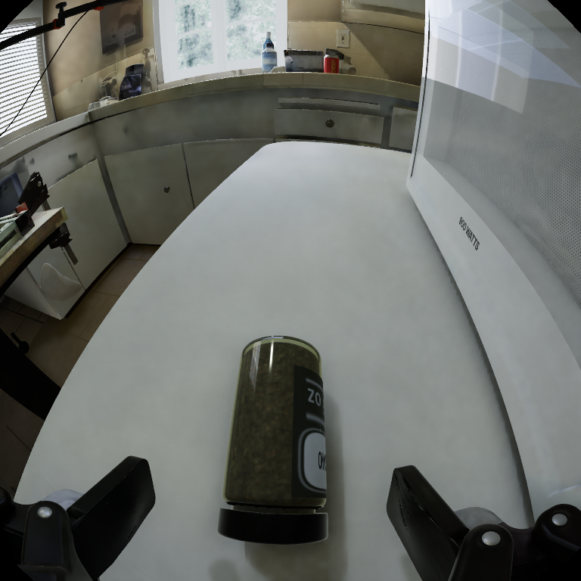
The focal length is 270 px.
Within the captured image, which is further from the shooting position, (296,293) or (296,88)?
(296,88)

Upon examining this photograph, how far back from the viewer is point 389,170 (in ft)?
1.463

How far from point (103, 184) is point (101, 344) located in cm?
153.7

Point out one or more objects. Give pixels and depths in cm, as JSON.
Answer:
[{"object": "glass container", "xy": [287, 478], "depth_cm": 7.9}]

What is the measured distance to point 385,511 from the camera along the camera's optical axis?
0.313 feet

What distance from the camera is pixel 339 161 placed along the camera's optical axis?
472 millimetres

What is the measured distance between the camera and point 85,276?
1189 millimetres

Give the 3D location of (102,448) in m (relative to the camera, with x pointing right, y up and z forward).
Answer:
(-0.113, -0.095, 0.113)

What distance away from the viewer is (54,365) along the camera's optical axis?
91.8cm

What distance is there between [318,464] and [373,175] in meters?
0.445

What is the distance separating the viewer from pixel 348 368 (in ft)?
0.526

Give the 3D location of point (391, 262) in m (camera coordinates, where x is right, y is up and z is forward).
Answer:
(0.095, 0.027, 0.238)

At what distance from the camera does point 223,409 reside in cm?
14.0

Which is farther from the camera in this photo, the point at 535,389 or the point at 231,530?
the point at 535,389

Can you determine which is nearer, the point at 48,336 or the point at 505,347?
the point at 505,347

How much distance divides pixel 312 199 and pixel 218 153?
0.933 meters

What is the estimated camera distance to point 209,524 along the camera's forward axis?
91 millimetres

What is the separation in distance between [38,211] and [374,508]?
1.485 m
